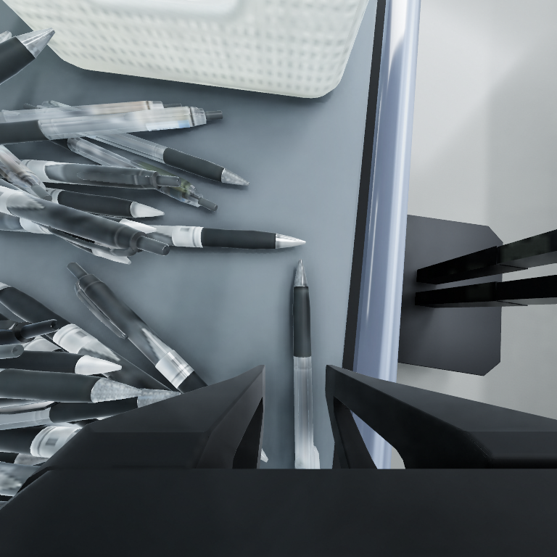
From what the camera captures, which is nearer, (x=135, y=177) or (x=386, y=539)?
(x=386, y=539)

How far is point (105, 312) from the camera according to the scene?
11.7 cm

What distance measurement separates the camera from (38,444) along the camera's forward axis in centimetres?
9.6

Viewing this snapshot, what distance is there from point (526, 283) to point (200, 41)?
28.43 inches

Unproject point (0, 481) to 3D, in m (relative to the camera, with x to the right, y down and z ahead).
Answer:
(-0.118, 0.086, 0.099)

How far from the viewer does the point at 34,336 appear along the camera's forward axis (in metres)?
0.09

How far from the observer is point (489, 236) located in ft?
3.17

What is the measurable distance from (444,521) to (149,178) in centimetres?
14.4

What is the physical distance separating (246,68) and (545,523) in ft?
0.57

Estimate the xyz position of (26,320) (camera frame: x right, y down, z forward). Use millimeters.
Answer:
(-126, 21, 117)

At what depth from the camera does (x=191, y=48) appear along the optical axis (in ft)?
0.39

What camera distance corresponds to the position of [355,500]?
23 millimetres

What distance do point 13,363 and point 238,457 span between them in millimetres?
101

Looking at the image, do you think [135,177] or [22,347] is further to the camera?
[135,177]

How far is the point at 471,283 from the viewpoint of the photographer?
940mm

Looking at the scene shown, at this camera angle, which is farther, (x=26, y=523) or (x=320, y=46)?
(x=320, y=46)

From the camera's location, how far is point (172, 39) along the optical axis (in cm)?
11.6
